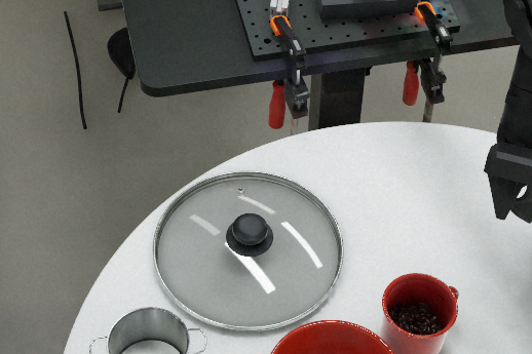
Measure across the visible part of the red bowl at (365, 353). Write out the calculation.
Real size ≈ 13.2 cm
Edges: (276, 344), (387, 344)
Size in pixels = 387 - 276 = 111 px
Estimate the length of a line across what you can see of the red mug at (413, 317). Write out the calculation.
Real size ≈ 8.7 cm
Edges: (382, 301), (446, 334)
Size in pixels = sqrt((446 - 382)^2 + (334 - 301)^2) = 72 px
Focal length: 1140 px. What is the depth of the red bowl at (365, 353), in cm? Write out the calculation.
Depth = focal length * real size / size in pixels = 1140 * 13.2 / 111 = 135.6 cm
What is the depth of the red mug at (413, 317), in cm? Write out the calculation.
Depth = focal length * real size / size in pixels = 1140 * 8.7 / 72 = 137.8 cm
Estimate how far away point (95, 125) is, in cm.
255.6
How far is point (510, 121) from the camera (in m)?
1.299
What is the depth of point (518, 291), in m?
1.475
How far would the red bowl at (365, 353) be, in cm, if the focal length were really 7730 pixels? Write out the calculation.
Depth = focal length * real size / size in pixels = 7730 * 13.2 / 111 = 919.2 cm
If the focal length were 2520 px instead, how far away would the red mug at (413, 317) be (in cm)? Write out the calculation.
Depth = focal length * real size / size in pixels = 2520 * 8.7 / 72 = 304.5 cm
